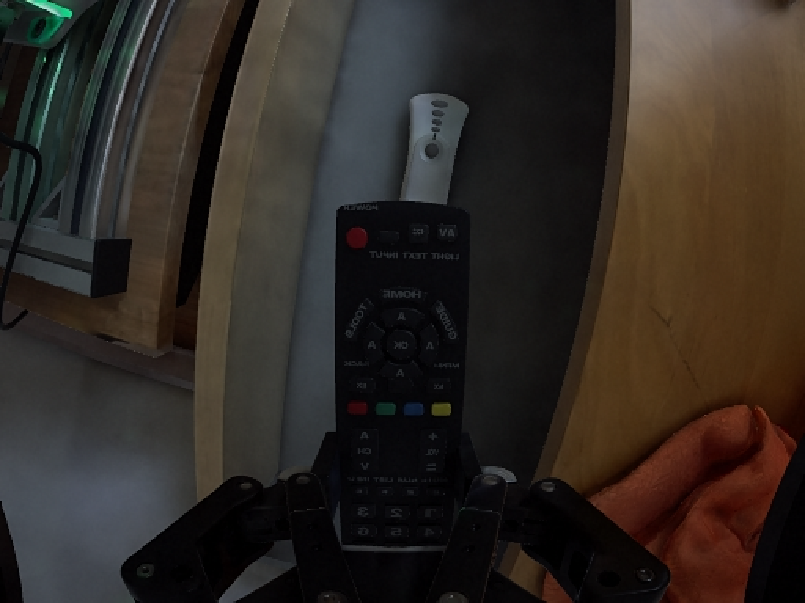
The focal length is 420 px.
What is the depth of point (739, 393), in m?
0.218
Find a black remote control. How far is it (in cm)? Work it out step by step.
Position in the image: (387, 506)
Edges: (335, 374), (464, 374)
Apparent span = 464 - 335 = 129 px
True span ≈ 4.8 cm
Distance from the camera = focal length * true span / apparent span = 420 * 4.8 / 129 = 15.6 cm
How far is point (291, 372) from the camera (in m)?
0.461
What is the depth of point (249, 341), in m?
0.322
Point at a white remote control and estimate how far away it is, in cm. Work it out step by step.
Position in the image: (430, 149)
Edges: (408, 145), (455, 150)
Apparent span = sqrt((455 - 408)^2 + (150 - 145)^2) = 47 px
True span ≈ 4.7 cm
Distance from the camera = focal length * true span / apparent span = 420 * 4.7 / 47 = 42.0 cm
